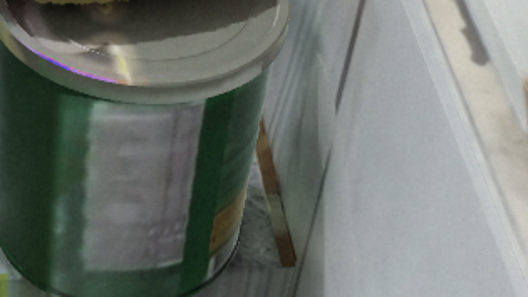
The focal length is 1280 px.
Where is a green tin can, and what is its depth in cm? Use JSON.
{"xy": [121, 62], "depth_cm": 52.7}
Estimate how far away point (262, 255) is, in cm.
65.6
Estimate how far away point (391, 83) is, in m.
0.50
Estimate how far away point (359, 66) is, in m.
0.54
